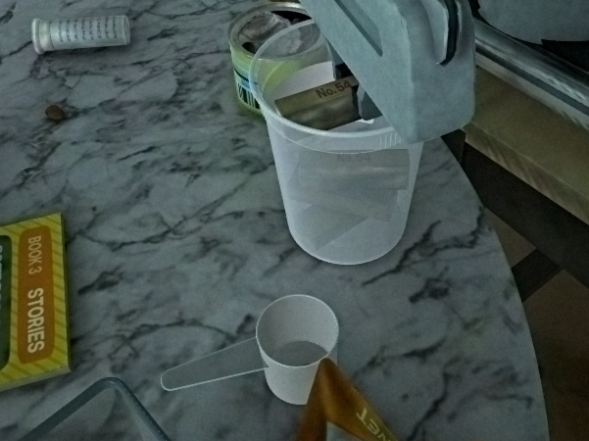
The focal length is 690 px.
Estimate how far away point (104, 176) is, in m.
0.546
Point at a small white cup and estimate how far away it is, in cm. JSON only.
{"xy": [303, 327], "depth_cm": 42.2}
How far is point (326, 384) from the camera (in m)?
0.350
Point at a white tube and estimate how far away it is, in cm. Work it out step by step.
Location: (107, 29)
Endpoints: (51, 35), (130, 29)
Span in the image = √((130 − 51)² + (35 − 29)²) = 79 px
True span ≈ 7.4 cm
Depth = focal length × true span / span in the image = 690 × 7.4 / 79 = 64.6 cm
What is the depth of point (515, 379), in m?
0.404
